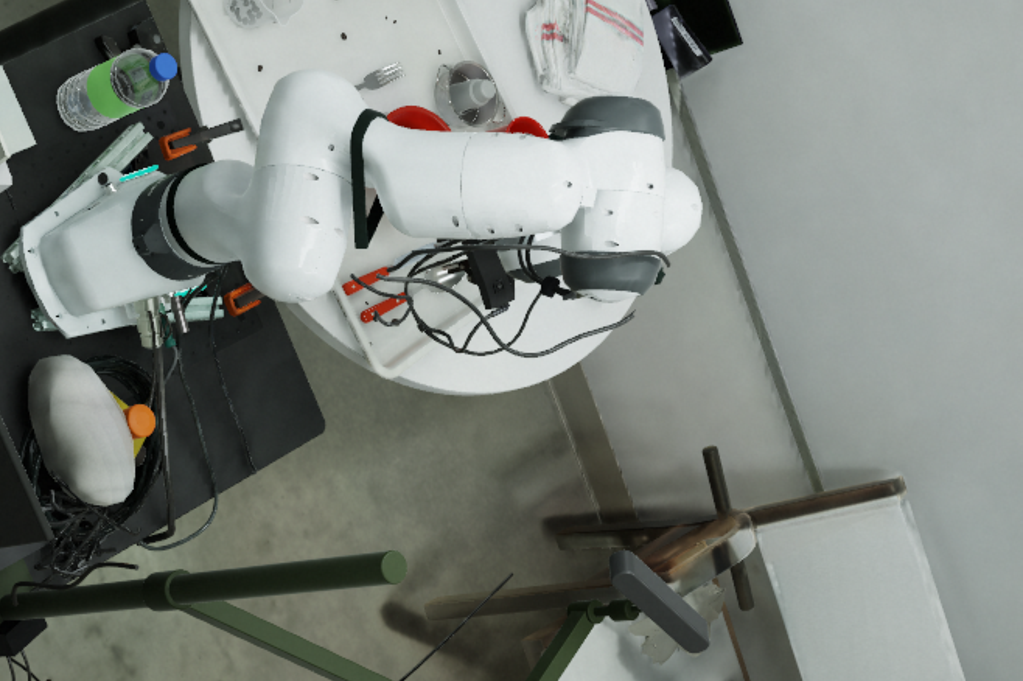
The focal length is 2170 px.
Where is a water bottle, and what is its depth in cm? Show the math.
Position in the image: (139, 86)
Edges: (105, 61), (129, 113)
Span in the image = sqrt((129 - 105)^2 + (113 - 61)^2) = 57 px
Actual span ≈ 6.4 cm
Distance = focal length * actual span / span in the image = 2170 * 6.4 / 57 = 243.6 cm
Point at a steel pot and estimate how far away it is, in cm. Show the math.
Position in the image: (440, 95)
Edges: (462, 61), (473, 127)
Span in the image = sqrt((473 - 462)^2 + (127 - 61)^2) = 67 px
Actual span ≈ 10.2 cm
Distance = focal length * actual span / span in the image = 2170 * 10.2 / 67 = 330.4 cm
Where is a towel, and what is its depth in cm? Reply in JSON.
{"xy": [602, 38], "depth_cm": 324.6}
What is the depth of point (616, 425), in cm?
411.7
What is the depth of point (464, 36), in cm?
315.7
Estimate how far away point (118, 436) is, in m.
2.402
